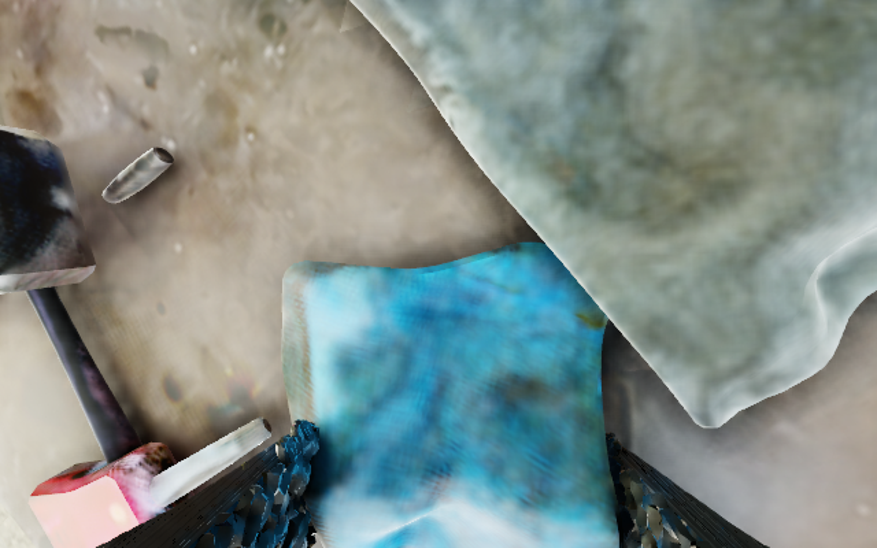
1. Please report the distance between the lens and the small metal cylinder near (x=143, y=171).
117 millimeters
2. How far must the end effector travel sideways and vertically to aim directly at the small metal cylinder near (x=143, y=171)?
83 millimeters left; 52 millimeters up
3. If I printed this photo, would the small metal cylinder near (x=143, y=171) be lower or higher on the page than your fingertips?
higher
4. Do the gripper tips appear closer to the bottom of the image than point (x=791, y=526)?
no
